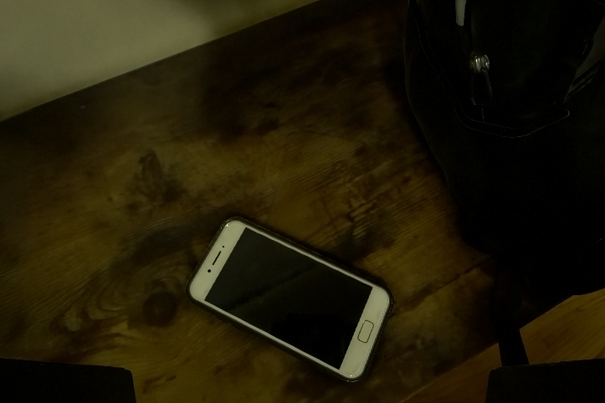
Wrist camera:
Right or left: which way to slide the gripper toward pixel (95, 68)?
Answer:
left
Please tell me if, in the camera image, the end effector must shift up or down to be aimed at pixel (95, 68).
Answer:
up
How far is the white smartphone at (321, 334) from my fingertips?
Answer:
approx. 18.7 centimetres
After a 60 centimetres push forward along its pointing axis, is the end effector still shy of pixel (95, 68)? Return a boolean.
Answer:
false
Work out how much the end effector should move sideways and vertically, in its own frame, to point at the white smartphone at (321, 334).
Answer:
right: 0.3 centimetres, then down: 10.1 centimetres
